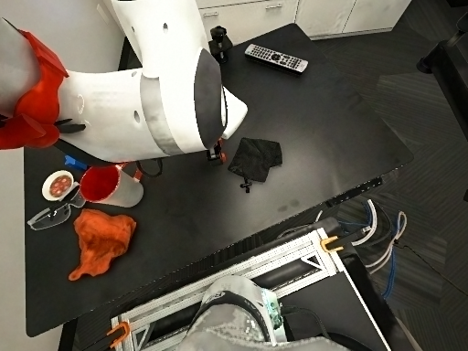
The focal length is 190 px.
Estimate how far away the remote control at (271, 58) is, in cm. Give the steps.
Actual span ≈ 20.5 cm
Edges: (245, 50), (306, 69)
Apparent span = √((306 − 245)² + (69 − 50)²) = 64 px
Depth = focal length × actual span ÷ apparent span = 190 × 20.5 ÷ 64 = 60.9 cm
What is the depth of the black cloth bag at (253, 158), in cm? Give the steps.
Actual span ≈ 13.2 cm
Edges: (238, 175), (271, 140)
Apparent span = √((271 − 238)² + (175 − 140)²) = 48 px
Depth = focal length × actual span ÷ apparent span = 190 × 13.2 ÷ 48 = 52.2 cm
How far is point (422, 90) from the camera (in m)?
1.50
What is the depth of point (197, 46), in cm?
19.4
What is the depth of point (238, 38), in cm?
173.4
